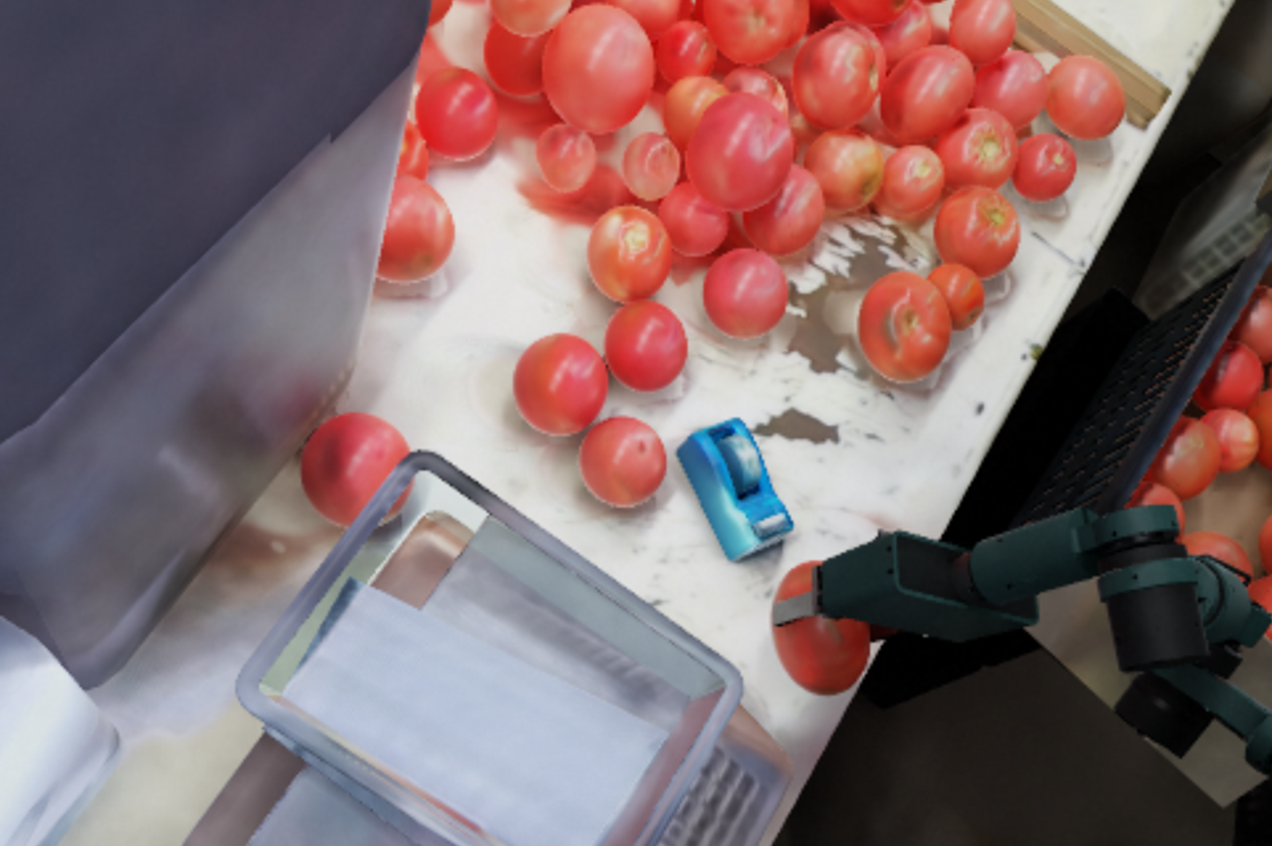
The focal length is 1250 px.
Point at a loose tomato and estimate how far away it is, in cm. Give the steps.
Pixel: (897, 352)
Opposite edges: (904, 272), (904, 382)
Size in the image = 382 - 272 = 110 px
Actual size ≈ 9.7 cm
Distance from the camera = focal length × actual size / size in the image = 1250 × 9.7 / 110 = 110.2 cm
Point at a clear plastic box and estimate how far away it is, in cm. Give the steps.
Pixel: (427, 736)
Opposite edges: (320, 566), (668, 823)
Size in the image = √((668 - 320)² + (823 - 566)²) = 433 px
Actual size ≈ 27.6 cm
Distance from the camera = focal length × actual size / size in the image = 1250 × 27.6 / 433 = 79.7 cm
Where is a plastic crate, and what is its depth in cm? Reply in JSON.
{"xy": [1143, 445], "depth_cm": 122.0}
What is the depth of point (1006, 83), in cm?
123.5
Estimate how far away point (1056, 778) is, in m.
2.073
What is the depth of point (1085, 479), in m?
1.330
